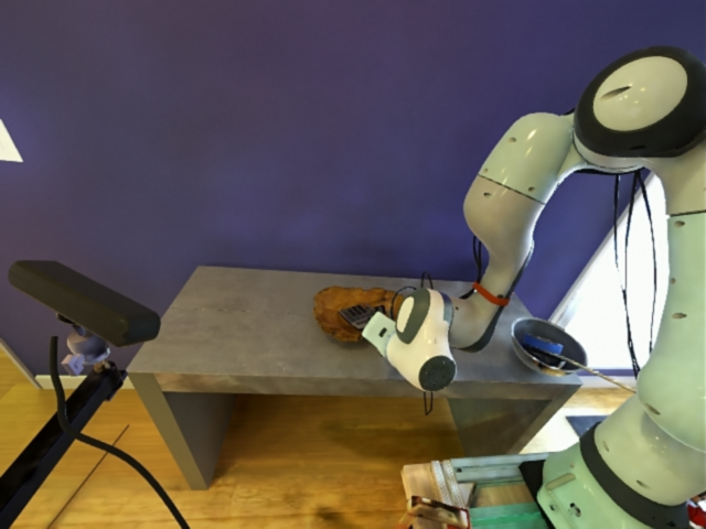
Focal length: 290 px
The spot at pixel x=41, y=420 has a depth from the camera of 128.0 cm.
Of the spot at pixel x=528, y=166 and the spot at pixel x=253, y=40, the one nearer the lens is the spot at pixel x=528, y=166.
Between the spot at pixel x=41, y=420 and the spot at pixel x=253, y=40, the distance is 175.8 cm.
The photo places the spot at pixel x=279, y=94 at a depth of 77.8 cm.
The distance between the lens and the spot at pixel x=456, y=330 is 52.9 cm.
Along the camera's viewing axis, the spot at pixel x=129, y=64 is 72.1 cm out.
